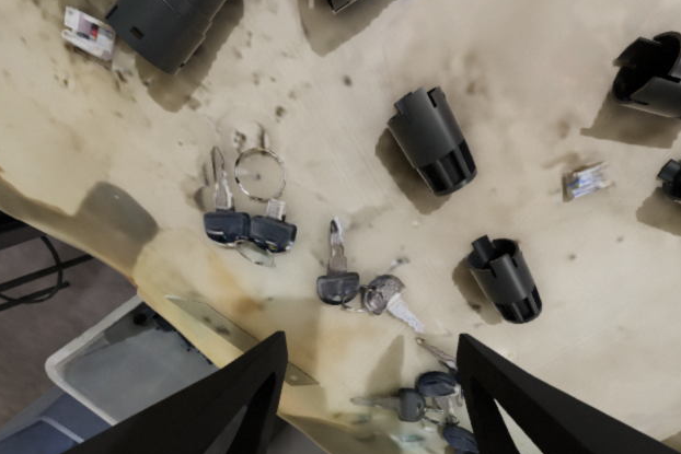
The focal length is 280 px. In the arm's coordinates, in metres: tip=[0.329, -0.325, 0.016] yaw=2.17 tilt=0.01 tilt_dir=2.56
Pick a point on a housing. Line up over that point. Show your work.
Housing: at (659, 81)
Going straight down, the gripper lands at: (369, 287)
Error right in the image ≈ 0.103 m
Error up in the image ≈ 0.093 m
Image right, in the arm's axes = (cos(yaw), sin(yaw)) = (cos(2.17), sin(2.17)) = (-0.564, 0.826)
Image up, in the arm's axes = (-sin(yaw), cos(yaw)) = (-0.826, -0.564)
Move = error right × image right + error up × image up = 0.103 × (-0.564, 0.826) + 0.093 × (-0.826, -0.564) = (-0.135, 0.033) m
New position = tip + move = (0.329, -0.325) + (-0.135, 0.033) = (0.194, -0.292) m
Length of the move = √((-0.135)² + 0.033²) = 0.139 m
Already lined up (within 0.02 m)? 0.139 ≥ 0.02, so no
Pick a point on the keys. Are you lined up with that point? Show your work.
Keys: at (281, 235)
Going straight down, the gripper lands at: (369, 287)
Error right in the image ≈ -0.044 m
Error up in the image ≈ 0.029 m
Image right, in the arm's axes = (cos(yaw), sin(yaw)) = (cos(2.17), sin(2.17)) = (-0.564, 0.826)
Image up, in the arm's axes = (-sin(yaw), cos(yaw)) = (-0.826, -0.564)
Move = error right × image right + error up × image up = -0.044 × (-0.564, 0.826) + 0.029 × (-0.826, -0.564) = (0.001, -0.053) m
New position = tip + move = (0.329, -0.325) + (0.001, -0.053) = (0.330, -0.378) m
Length of the move = √(0.001² + (-0.053)²) = 0.053 m
Lined up (within 0.02 m)? 0.053 ≥ 0.02, so no
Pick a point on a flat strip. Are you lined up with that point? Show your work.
Flat strip: at (223, 329)
Going straight down, the gripper lands at: (369, 287)
Error right in the image ≈ -0.089 m
Error up in the image ≈ -0.034 m
Image right, in the arm's axes = (cos(yaw), sin(yaw)) = (cos(2.17), sin(2.17)) = (-0.564, 0.826)
Image up, in the arm's axes = (-sin(yaw), cos(yaw)) = (-0.826, -0.564)
Move = error right × image right + error up × image up = -0.089 × (-0.564, 0.826) + (-0.034) × (-0.826, -0.564) = (0.078, -0.054) m
New position = tip + move = (0.329, -0.325) + (0.078, -0.054) = (0.407, -0.379) m
Length of the move = √(0.078² + (-0.054)²) = 0.095 m
Lined up (within 0.02 m)? 0.095 ≥ 0.02, so no
